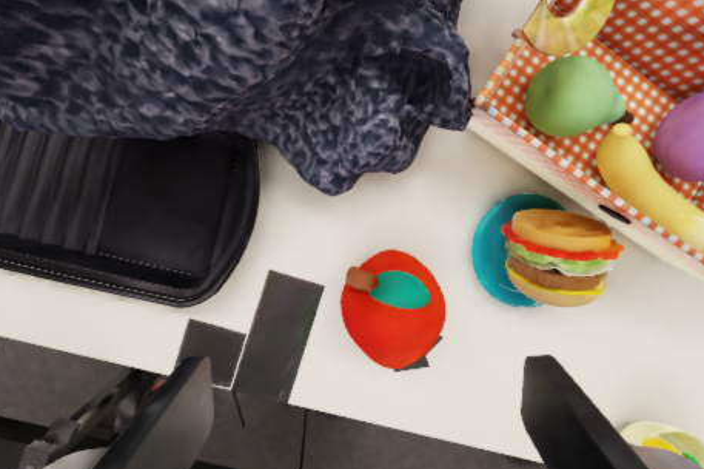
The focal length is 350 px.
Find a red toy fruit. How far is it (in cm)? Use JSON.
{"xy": [384, 324], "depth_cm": 23.1}
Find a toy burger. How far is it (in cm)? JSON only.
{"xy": [559, 244], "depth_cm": 23.9}
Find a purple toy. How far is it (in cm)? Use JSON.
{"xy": [700, 150], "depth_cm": 26.9}
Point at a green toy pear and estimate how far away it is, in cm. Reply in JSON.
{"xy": [578, 79], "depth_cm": 25.2}
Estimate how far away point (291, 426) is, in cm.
107.4
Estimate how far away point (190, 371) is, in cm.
8.6
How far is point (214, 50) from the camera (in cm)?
15.4
